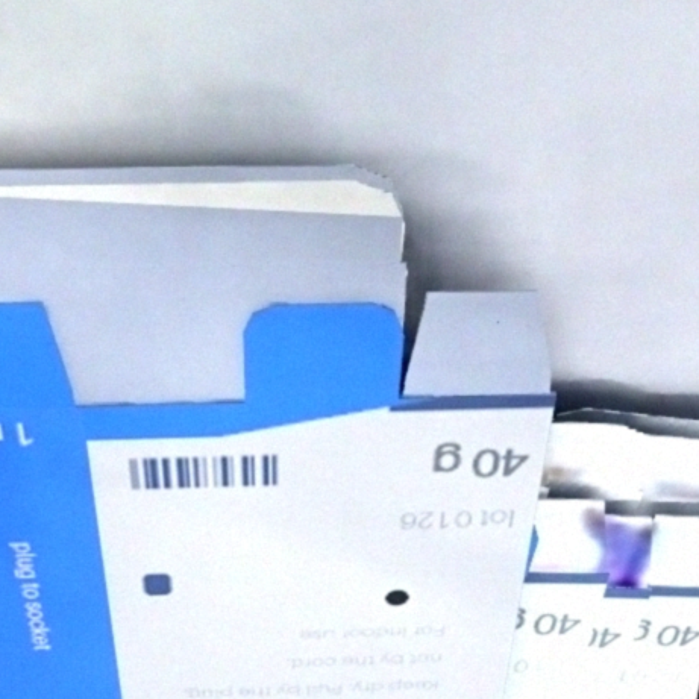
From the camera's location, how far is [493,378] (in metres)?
0.150

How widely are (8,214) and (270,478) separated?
51 millimetres

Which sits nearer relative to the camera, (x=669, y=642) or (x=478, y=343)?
(x=478, y=343)

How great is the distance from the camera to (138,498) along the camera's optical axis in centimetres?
15.7

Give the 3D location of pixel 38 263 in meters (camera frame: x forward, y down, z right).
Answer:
(0.135, -0.010, -0.037)

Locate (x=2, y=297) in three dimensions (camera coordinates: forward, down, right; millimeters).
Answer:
(137, -6, -42)

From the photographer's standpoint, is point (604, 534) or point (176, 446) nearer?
point (176, 446)

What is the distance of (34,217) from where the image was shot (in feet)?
0.430

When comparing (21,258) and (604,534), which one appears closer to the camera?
(21,258)

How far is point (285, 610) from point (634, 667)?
0.067 meters

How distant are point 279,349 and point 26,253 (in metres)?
0.033

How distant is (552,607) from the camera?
0.605 feet

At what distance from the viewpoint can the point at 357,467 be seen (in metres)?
0.157

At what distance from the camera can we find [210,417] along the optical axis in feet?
0.490

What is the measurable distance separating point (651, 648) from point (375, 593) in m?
0.056

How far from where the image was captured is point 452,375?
0.490ft

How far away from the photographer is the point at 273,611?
0.565 ft
